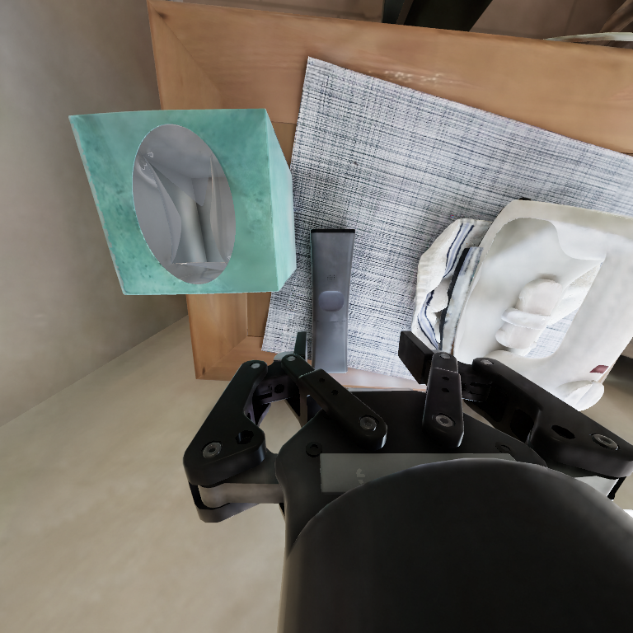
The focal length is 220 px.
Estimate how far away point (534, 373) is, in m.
0.202
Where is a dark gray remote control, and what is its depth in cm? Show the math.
Location: (327, 277)
Opposite edges: (332, 228), (332, 321)
Size in pixels = 321 − 228 = 93 px
Physical size ≈ 11.0 cm
Distance = focal length × physical size ÷ size in pixels = 220 × 11.0 ÷ 93 = 26.0 cm
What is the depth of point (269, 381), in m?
0.112
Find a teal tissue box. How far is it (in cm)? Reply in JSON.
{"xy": [208, 167], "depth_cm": 13.9}
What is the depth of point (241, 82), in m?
0.221
